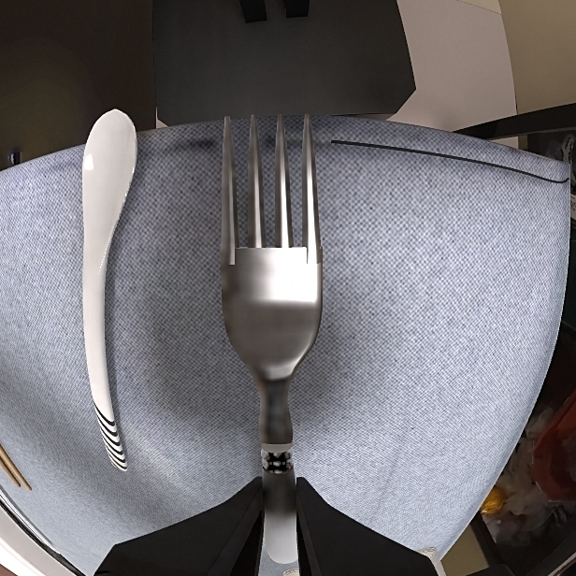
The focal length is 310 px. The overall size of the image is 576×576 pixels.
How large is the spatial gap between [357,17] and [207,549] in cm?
84.0

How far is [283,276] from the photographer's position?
7.4 cm

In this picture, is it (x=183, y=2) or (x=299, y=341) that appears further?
(x=183, y=2)

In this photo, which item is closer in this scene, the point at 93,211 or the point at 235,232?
the point at 235,232

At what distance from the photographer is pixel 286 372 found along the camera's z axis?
0.244 feet

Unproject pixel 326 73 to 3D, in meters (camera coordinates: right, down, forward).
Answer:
(0.085, -0.471, 0.563)

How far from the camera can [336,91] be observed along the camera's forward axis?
22.71 inches

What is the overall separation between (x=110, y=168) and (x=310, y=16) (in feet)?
2.362

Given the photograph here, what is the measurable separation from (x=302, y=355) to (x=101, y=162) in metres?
0.099

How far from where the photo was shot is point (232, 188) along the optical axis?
0.218ft

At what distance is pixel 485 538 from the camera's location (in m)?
0.483

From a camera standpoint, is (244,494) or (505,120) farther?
(505,120)

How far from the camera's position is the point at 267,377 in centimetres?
7.4

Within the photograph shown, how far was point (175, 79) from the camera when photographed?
1.848 feet

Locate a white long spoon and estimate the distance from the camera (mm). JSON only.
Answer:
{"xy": [110, 149], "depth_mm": 93}

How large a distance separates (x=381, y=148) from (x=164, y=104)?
0.687 m

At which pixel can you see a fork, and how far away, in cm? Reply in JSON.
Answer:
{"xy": [281, 337], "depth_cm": 7.5}

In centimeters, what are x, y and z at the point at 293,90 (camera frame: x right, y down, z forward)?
(1.0, -42.9, 57.7)

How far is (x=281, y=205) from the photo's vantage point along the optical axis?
68 mm
